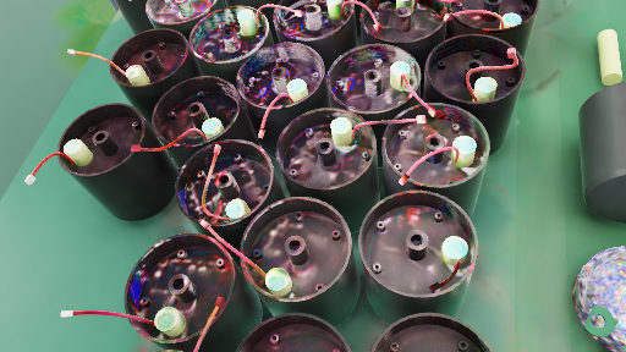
the black case at column 121, row 175 depth from viewpoint - 39.2 cm.
range to the surface at column 198, row 67 - 47.1 cm.
distance between the black case at column 121, row 175 and the surface at column 377, row 296 - 22.0 cm.
distance from the surface at column 483, row 229 to the surface at column 545, row 109 - 13.8 cm.
front-most of the surface at column 377, row 296, the surface at column 139, row 51 - The surface at column 377, row 296.
depth of the surface at column 483, row 229 - 39.8 cm.
the surface at column 585, row 116 range from camera - 38.1 cm.
